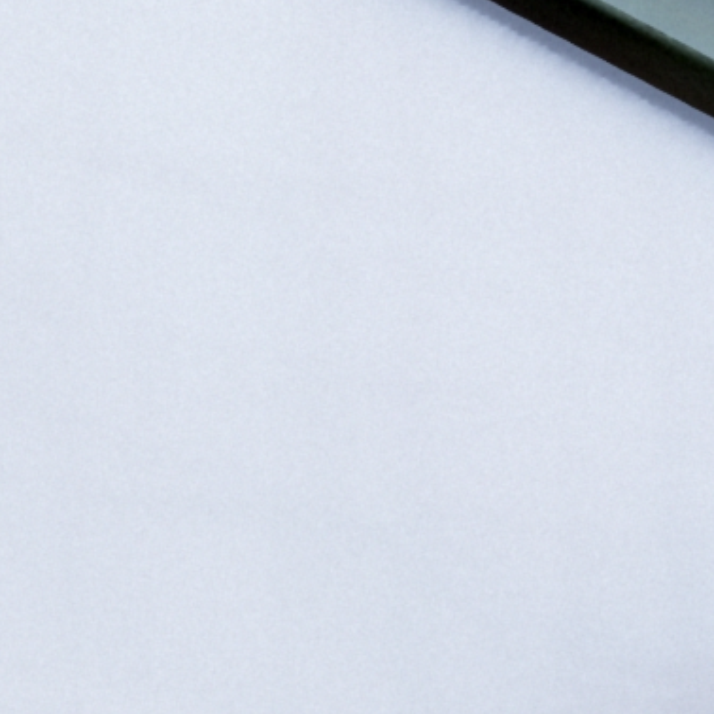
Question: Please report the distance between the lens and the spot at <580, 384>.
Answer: Roughly 533 millimeters from the viewpoint.

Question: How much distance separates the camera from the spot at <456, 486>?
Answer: Looks like 517 millimeters.

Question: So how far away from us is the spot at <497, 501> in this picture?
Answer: About 518 millimeters.

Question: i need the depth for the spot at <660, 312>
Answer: The spot at <660, 312> sits about 545 millimeters away.

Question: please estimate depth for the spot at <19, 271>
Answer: That's 510 millimeters.

